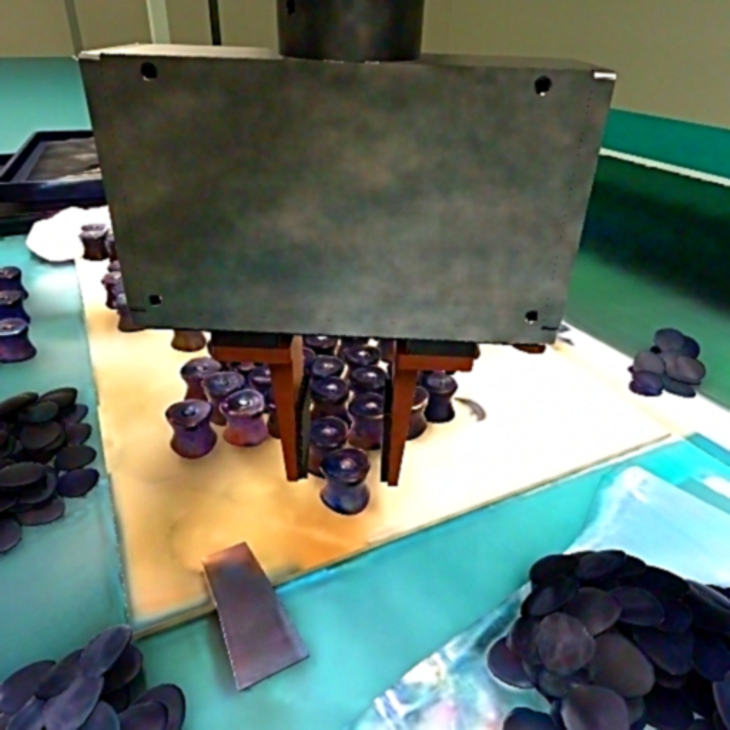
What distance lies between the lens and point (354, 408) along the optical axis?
30.4 cm

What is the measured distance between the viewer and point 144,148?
0.561 feet

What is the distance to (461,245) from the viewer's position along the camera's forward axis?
18.2 centimetres

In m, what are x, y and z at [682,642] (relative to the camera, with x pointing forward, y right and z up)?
(0.193, 0.103, -0.090)

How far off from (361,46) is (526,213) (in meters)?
0.07

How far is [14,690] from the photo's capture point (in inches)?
7.77

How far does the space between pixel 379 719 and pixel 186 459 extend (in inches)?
6.18

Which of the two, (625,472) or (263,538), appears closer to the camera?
(263,538)

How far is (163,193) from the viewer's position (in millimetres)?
178

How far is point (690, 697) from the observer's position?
0.20 m

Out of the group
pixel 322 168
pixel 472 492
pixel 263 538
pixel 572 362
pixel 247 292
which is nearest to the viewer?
pixel 322 168

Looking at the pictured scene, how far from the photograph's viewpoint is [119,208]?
0.18 metres

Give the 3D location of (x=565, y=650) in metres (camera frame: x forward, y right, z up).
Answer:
(0.195, 0.066, -0.094)

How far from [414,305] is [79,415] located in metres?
0.23

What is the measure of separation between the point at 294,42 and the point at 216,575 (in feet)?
0.63

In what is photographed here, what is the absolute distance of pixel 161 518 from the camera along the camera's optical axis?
265 mm

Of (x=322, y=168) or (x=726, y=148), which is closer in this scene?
(x=322, y=168)
